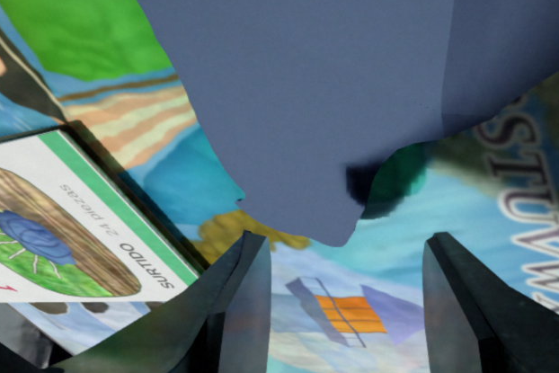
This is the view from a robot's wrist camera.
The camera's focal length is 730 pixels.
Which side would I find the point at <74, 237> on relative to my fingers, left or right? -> left
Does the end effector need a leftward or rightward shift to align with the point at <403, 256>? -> right
